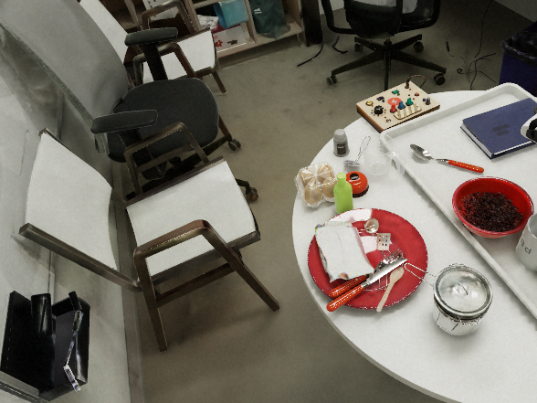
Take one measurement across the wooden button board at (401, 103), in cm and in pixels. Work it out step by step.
True size ≈ 20.2 cm
Endpoints: (364, 119), (427, 93)
Size in pixels = √((427 - 364)² + (119 - 93)²) = 68 px
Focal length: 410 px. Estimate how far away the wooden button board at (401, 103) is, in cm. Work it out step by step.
Distance from the camera = focal length · true size / size in pixels = 410 · 20.2 / 68 = 121.8 cm
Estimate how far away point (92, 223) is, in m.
1.338
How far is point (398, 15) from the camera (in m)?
2.063
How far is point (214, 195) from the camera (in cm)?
158.7
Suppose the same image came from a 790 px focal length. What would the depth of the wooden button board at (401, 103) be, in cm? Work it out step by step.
Distance from the camera = focal length · true size / size in pixels = 790 · 20.2 / 68 = 234.7 cm
